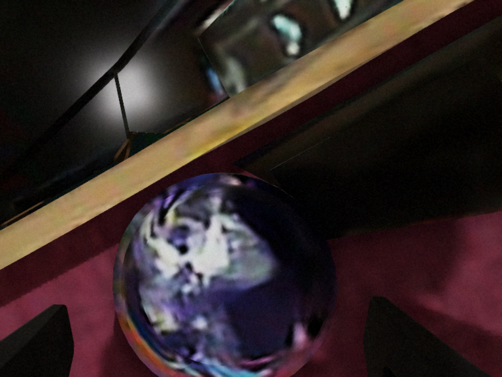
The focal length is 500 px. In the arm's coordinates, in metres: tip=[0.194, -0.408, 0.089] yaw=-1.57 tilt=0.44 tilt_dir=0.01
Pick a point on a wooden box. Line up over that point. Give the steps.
Wooden box: at (220, 122)
Spot straight below the gripper: (221, 305)
Offset right in the image ≈ -0.001 m
Offset up in the image ≈ 0.044 m
Image right, in the arm's axes = (cos(yaw), sin(yaw)) = (cos(-1.57), sin(-1.57)) = (0.001, -1.000)
Image up, in the arm's axes = (-sin(yaw), cos(yaw)) = (1.000, 0.001)
Move = offset right * image right + offset up * image up = -0.001 * (0.001, -1.000) + 0.044 * (1.000, 0.001) = (0.044, 0.001) m
Target = tip + move = (0.194, -0.408) + (0.044, 0.001) = (0.238, -0.407) m
Length of the move = sqrt(0.044^2 + 0.001^2) = 0.044 m
Lined up to begin with (within 0.02 m)? 0.044 >= 0.02, so no
